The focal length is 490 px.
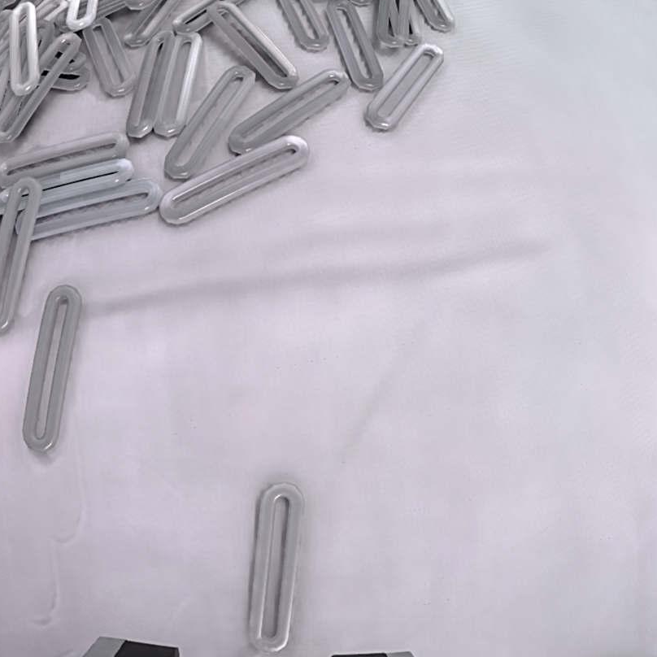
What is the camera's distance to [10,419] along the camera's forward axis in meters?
0.145

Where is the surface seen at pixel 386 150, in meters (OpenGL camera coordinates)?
(0.023, 0.069, -0.180)

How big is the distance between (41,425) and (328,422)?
10.0 cm

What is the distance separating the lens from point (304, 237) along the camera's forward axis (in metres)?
0.169

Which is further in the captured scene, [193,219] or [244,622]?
[193,219]

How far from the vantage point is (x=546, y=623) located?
0.482 feet

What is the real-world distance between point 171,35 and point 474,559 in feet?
0.782

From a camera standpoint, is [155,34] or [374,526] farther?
[155,34]

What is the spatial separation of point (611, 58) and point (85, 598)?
0.355 m

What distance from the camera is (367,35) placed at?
194 mm

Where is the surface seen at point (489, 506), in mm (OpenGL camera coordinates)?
(57, -60, -155)

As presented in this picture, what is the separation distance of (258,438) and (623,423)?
5.57 inches

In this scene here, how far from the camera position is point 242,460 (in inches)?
5.92

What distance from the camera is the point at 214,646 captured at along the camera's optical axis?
5.32 inches

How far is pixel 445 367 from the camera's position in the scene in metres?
0.164

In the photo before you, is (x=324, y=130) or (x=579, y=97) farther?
(x=579, y=97)

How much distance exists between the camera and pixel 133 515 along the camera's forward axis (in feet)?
0.467
